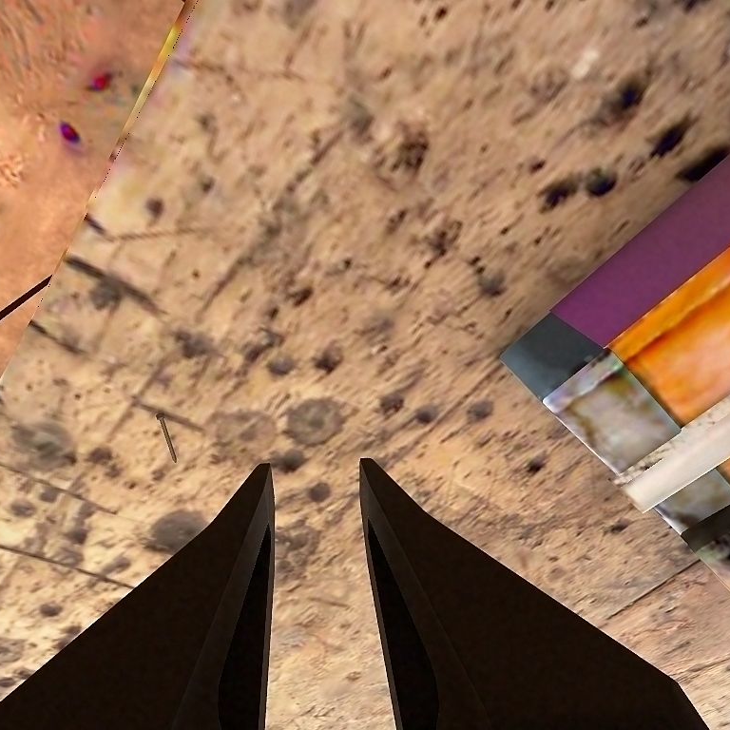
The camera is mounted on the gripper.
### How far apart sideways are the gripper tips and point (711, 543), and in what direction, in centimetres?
From here, 13.9 cm to the right.

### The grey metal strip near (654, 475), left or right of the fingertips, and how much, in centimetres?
Roughly 11.3 cm to the right for the grey metal strip near (654, 475).

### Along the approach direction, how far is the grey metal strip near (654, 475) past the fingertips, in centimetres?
Roughly 2.3 cm ahead of the tips.

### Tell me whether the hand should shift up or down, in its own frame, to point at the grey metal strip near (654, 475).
To aim directly at the grey metal strip near (654, 475), the end effector must shift, in its own frame, down.

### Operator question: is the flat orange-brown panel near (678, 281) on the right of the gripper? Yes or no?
Yes

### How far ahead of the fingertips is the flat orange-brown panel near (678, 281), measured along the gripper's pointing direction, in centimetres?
About 3.0 cm along the axis.

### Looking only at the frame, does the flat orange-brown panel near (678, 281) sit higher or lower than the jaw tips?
In the frame, the flat orange-brown panel near (678, 281) appears higher than the jaw tips.

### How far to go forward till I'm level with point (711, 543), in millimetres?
Point (711, 543) is 18 mm ahead.

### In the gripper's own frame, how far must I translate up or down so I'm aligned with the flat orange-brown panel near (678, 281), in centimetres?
The TCP, moving up or down in the gripper's frame to center on the flat orange-brown panel near (678, 281), needs to go 4.3 cm up.

